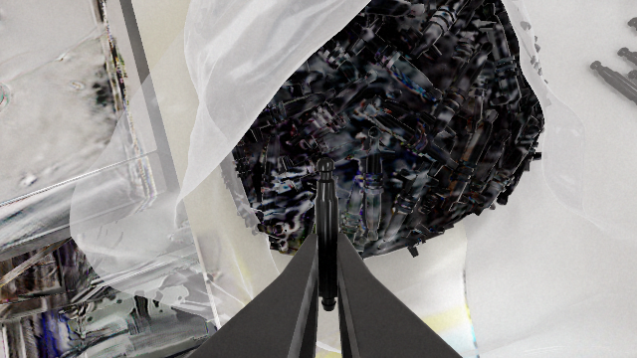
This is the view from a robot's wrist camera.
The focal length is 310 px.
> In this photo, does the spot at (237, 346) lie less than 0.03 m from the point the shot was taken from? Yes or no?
No.
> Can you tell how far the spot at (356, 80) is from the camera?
0.163 m.
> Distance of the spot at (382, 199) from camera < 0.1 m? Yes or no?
No.
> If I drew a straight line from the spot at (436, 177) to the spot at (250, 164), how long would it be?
0.104 m.
